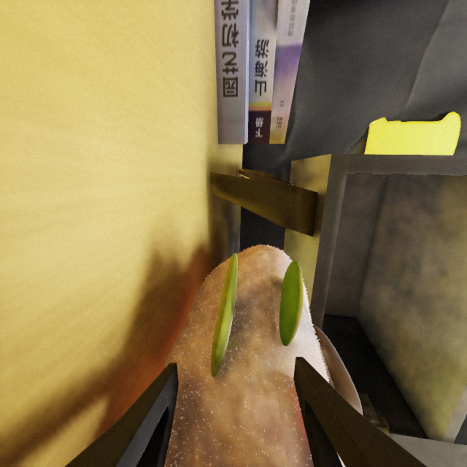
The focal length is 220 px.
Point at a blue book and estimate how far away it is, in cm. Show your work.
Position in the image: (227, 47)
Endpoints: (215, 72), (248, 72)
Size in the image = 248 - 215 = 33 px
True size ≈ 3.7 cm
Depth = focal length · true size / size in the image = 220 · 3.7 / 33 = 24.7 cm
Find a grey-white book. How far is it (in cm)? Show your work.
Position in the image: (261, 36)
Endpoints: (248, 71), (273, 72)
Size in the image = √((273 - 248)² + (72 - 71)²) = 25 px
True size ≈ 2.9 cm
Depth = focal length · true size / size in the image = 220 · 2.9 / 25 = 25.5 cm
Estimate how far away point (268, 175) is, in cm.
45.9
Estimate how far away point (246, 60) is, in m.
0.23
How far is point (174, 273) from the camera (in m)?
0.15
